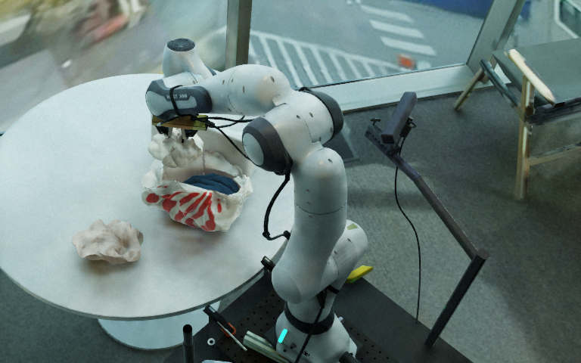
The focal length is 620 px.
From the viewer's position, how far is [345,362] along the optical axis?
1.53 metres

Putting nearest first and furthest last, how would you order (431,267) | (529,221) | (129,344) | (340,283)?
(340,283) < (129,344) < (431,267) < (529,221)

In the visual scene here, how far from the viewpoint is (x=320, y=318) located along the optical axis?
1501mm

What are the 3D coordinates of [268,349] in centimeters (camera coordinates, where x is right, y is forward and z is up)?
(-5.7, 161.7, -43.9)

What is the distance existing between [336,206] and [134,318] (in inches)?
29.85

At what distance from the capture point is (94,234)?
1758 millimetres

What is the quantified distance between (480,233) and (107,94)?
180.9cm

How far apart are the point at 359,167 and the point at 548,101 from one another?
0.93 meters

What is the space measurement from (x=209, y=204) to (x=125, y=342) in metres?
0.90

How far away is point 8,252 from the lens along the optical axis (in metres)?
1.76

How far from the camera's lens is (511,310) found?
2.68m

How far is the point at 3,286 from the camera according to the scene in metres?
2.49

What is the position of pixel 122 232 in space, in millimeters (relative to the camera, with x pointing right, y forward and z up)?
(-483, 1778, -147)

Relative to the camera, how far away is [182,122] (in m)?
1.59

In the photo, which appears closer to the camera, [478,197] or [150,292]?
[150,292]

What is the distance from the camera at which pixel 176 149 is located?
68.68 inches

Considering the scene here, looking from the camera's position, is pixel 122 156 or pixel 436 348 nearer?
pixel 436 348
